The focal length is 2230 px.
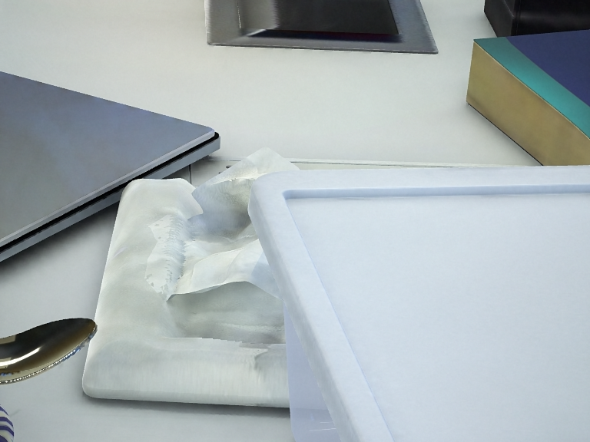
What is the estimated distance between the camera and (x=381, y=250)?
37.77 inches

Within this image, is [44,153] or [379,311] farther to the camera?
[44,153]

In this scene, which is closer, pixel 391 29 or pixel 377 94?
pixel 377 94

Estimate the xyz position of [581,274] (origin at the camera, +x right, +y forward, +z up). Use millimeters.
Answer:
(122, 948, -23)

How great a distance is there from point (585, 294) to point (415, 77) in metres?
0.610

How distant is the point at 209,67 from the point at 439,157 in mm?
208

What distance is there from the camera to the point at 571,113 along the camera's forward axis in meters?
1.353

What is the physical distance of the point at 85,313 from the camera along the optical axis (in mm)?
1159

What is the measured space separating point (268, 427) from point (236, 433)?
0.017m

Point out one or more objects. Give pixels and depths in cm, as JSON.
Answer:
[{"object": "white crumpled packaging", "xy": [227, 228], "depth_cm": 122.0}, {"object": "silver utensil", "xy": [54, 335], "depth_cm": 90.9}]

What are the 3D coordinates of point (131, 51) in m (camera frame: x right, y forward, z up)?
(-0.113, 1.542, 0.118)

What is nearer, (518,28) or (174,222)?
(174,222)

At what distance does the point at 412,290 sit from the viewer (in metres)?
0.924

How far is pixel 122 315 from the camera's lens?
109.4 centimetres

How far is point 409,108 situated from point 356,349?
612 mm

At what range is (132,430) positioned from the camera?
1.047 metres

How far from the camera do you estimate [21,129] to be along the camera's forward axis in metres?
1.337

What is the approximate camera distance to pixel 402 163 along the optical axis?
1373 millimetres
